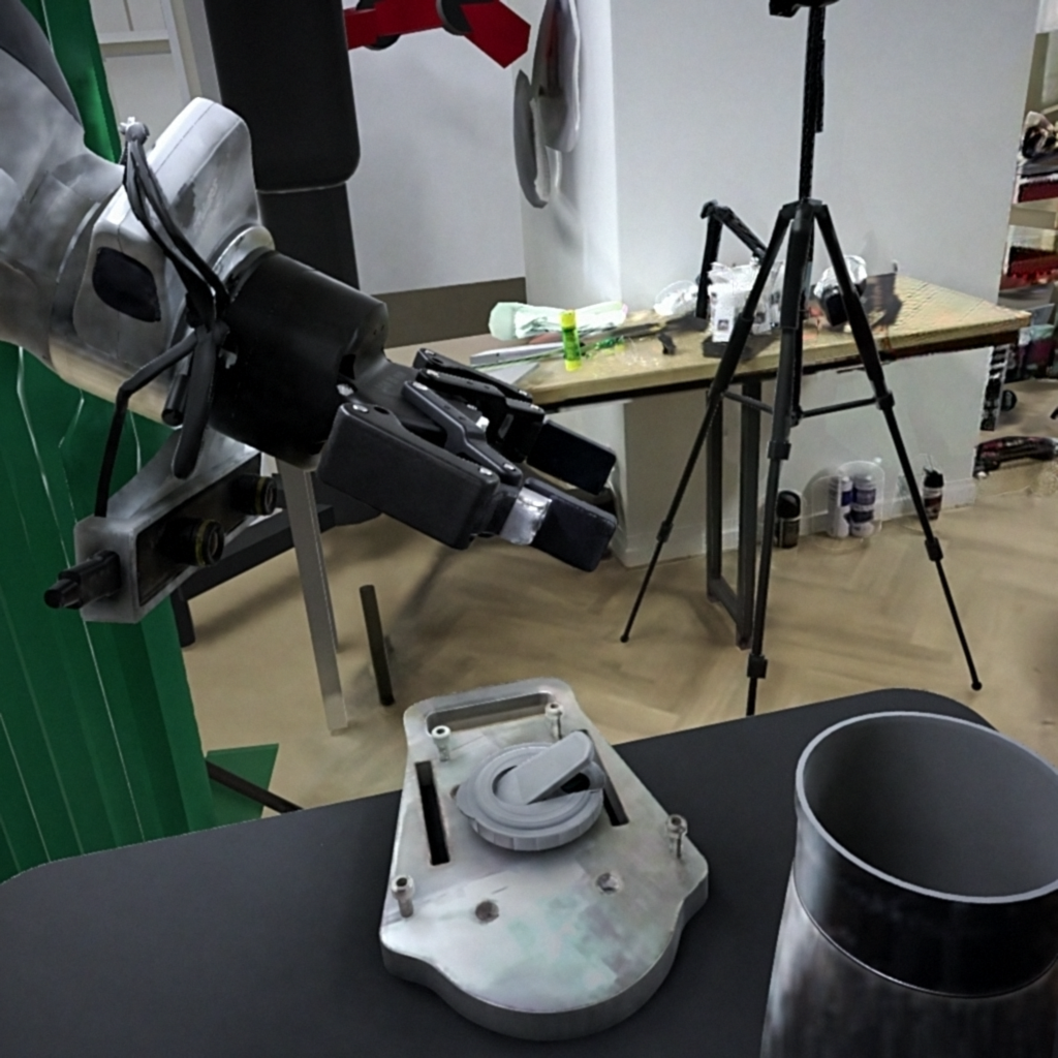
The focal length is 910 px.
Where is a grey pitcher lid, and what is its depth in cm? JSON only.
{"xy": [566, 790], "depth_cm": 58.1}
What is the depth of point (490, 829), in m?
0.542
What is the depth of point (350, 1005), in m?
0.484
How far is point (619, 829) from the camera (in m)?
0.556
